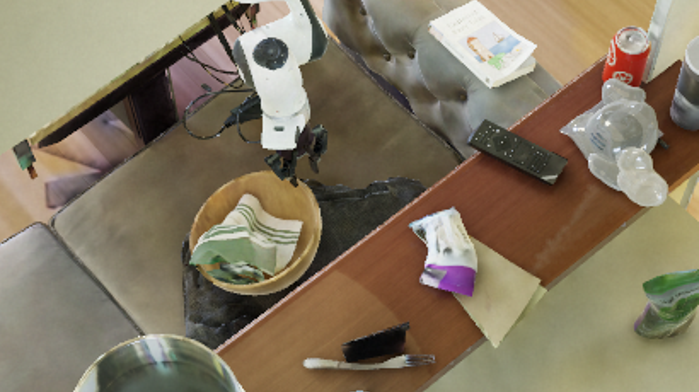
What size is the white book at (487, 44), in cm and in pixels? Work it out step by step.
Physical size ≈ 20.5 cm
Opposite edges: (451, 11), (521, 74)
Size in pixels = √((521 − 451)² + (74 − 11)²) = 94 px
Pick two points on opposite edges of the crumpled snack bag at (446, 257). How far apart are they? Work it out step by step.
Physical size ≈ 12.8 cm
Opposite edges: (438, 213), (452, 291)
Size in pixels = √((452 − 438)² + (291 − 213)²) = 79 px
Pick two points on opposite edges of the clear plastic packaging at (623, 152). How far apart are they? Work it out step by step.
Physical size ≈ 13.3 cm
Opposite edges: (599, 178), (656, 119)
Size in pixels = √((656 − 599)² + (178 − 119)²) = 82 px
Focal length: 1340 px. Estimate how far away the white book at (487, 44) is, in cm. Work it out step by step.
Distance from the camera = focal length × physical size ÷ size in pixels = 1340 × 20.5 ÷ 94 = 292.2 cm
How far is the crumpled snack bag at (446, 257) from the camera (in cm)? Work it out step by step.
Distance from the camera = focal length × physical size ÷ size in pixels = 1340 × 12.8 ÷ 79 = 217.1 cm
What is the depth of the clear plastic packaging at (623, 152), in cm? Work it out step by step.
Distance from the camera = focal length × physical size ÷ size in pixels = 1340 × 13.3 ÷ 82 = 217.3 cm
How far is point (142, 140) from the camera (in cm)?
310.3
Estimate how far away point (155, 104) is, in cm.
301.8
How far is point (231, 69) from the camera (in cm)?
374.1
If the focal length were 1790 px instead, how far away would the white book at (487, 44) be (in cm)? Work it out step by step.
Distance from the camera = focal length × physical size ÷ size in pixels = 1790 × 20.5 ÷ 94 = 390.4 cm
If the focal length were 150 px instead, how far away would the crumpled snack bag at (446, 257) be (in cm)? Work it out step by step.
Distance from the camera = focal length × physical size ÷ size in pixels = 150 × 12.8 ÷ 79 = 24.3 cm
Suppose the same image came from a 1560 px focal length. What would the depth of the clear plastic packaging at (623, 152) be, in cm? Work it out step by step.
Distance from the camera = focal length × physical size ÷ size in pixels = 1560 × 13.3 ÷ 82 = 253.0 cm
